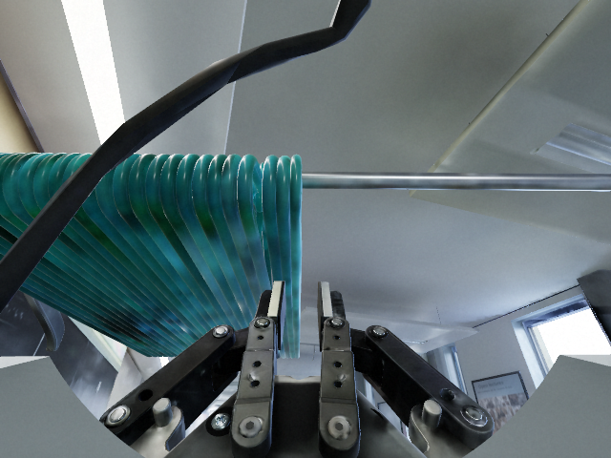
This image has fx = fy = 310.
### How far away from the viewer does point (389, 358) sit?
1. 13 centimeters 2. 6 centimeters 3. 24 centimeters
1. 13 centimeters

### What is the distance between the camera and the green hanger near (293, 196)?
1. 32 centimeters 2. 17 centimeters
2. 17 centimeters

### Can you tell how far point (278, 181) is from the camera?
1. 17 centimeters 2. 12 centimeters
1. 17 centimeters

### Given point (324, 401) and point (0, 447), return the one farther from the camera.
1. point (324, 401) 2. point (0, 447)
1. point (324, 401)

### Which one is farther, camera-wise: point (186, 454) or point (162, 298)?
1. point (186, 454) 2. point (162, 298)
2. point (162, 298)

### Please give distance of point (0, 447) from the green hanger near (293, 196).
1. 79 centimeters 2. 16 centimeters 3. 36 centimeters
2. 16 centimeters

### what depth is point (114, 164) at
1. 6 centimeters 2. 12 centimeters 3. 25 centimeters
1. 6 centimeters

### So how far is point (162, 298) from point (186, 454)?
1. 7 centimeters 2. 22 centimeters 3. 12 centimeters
2. 22 centimeters

